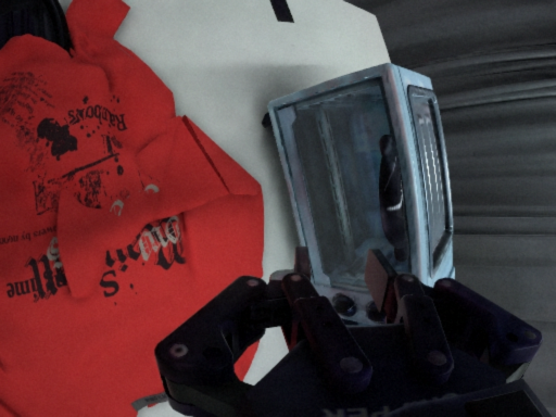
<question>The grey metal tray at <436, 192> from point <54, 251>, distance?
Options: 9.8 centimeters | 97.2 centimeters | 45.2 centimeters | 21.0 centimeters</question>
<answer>45.2 centimeters</answer>
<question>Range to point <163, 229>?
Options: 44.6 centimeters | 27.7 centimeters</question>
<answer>27.7 centimeters</answer>
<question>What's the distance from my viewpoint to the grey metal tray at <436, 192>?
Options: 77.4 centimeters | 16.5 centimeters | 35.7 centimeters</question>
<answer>35.7 centimeters</answer>
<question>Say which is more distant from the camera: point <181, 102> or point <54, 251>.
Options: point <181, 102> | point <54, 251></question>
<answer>point <181, 102></answer>
